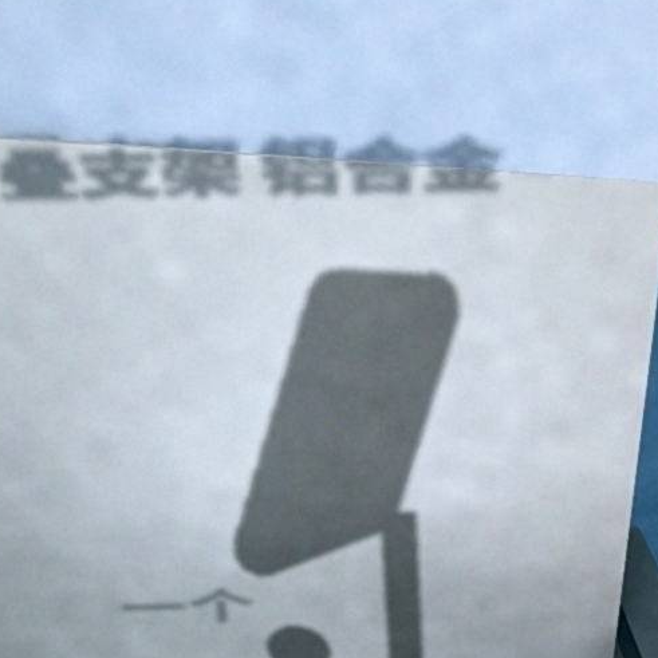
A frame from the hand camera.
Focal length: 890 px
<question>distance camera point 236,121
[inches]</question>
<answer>About 2.4 in.</answer>
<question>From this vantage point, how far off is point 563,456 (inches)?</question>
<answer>About 2.8 in.</answer>
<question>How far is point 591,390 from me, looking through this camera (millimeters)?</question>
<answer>About 68 mm.</answer>
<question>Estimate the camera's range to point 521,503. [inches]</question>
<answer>About 2.8 in.</answer>
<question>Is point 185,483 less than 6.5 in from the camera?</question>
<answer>Yes.</answer>
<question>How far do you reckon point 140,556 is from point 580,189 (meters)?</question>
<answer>About 0.046 m.</answer>
